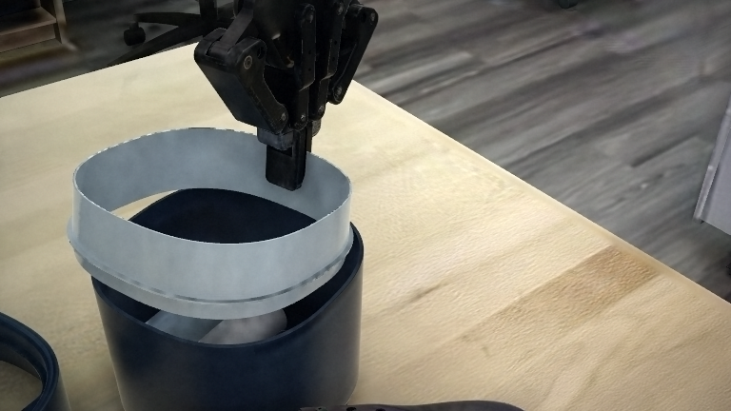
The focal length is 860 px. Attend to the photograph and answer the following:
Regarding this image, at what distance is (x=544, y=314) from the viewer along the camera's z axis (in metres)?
0.565

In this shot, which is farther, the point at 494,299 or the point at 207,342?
the point at 494,299

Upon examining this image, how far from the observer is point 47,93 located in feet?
2.645

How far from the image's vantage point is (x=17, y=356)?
51.1 cm

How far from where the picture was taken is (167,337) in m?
0.408

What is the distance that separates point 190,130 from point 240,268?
0.450ft

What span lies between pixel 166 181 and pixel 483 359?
220 millimetres

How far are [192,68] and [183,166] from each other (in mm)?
380

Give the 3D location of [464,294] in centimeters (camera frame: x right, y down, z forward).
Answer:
(6.7, 6.0, 58.1)

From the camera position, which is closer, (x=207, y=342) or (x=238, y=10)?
(x=238, y=10)

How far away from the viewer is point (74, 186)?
15.98 inches

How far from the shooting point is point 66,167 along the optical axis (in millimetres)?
702

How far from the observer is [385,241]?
0.628 meters

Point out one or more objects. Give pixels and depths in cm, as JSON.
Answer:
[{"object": "light grey ring", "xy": [174, 153], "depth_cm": 49.0}]

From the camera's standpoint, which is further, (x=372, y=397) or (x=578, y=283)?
(x=578, y=283)

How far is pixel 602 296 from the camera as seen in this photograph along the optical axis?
581mm

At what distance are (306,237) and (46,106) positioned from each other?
19.02 inches

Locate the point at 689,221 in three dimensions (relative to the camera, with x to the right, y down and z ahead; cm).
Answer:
(80.2, 3.9, 212.7)
